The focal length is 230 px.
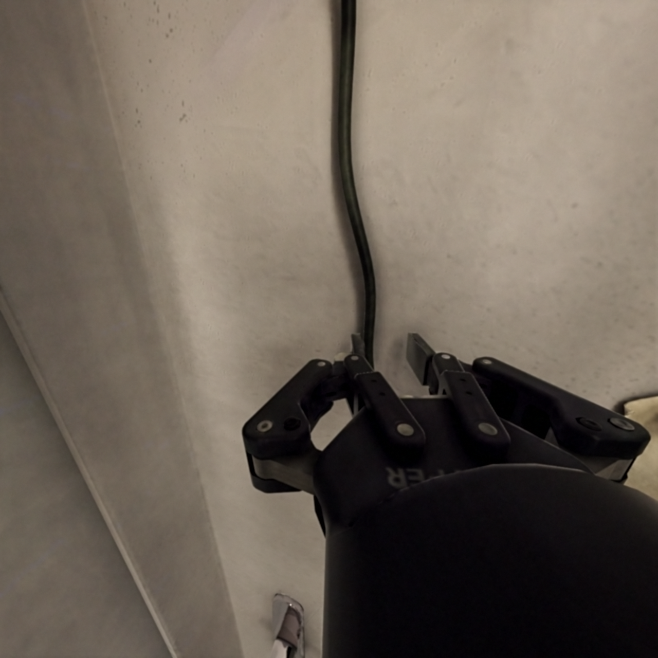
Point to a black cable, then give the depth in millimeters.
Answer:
(343, 111), 134 millimeters

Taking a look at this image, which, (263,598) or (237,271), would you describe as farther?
(263,598)

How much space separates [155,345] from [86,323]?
0.068 meters

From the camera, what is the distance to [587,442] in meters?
0.075

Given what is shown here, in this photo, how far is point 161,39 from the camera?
169mm

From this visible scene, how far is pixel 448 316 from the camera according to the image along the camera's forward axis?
6.93 inches

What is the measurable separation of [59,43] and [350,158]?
231 mm

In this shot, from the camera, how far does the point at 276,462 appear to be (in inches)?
3.08

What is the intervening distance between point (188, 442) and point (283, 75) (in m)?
0.408

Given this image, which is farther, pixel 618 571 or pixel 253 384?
pixel 253 384

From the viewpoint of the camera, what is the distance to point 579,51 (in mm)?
116

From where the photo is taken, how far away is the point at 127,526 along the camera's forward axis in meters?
0.260

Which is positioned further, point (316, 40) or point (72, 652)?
point (72, 652)

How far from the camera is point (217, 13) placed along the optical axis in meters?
0.154

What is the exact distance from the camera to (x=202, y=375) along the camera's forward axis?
27.8 centimetres

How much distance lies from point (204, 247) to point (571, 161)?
0.268 meters

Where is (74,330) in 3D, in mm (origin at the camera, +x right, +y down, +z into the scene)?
(-214, 2, 195)

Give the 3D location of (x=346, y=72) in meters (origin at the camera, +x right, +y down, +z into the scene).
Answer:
(0.009, -0.141, 0.127)
